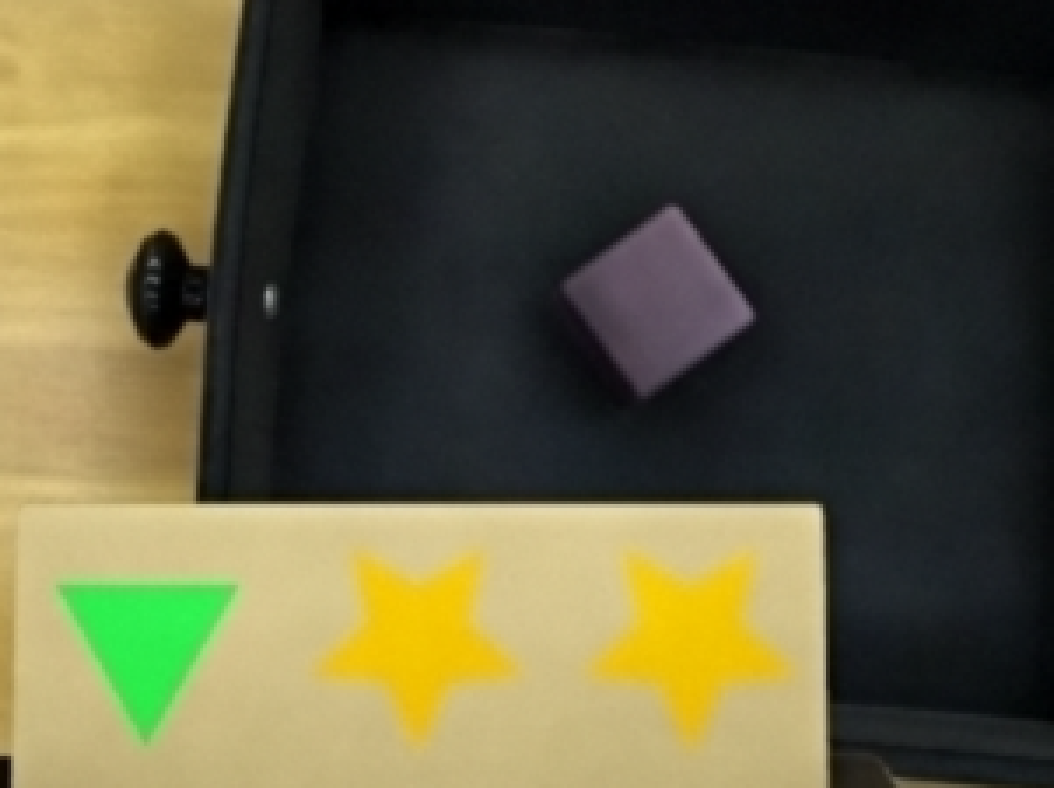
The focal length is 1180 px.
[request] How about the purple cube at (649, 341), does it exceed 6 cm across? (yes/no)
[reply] No.
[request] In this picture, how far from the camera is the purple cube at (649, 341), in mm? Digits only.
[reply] 203
